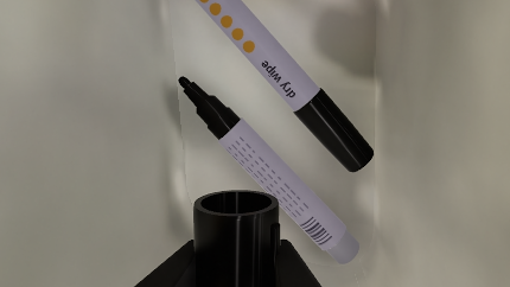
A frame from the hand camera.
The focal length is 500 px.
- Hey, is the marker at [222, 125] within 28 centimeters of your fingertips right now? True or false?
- true
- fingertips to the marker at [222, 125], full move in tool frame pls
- 1.6 centimeters left, then 1.7 centimeters down, then 11.9 centimeters forward
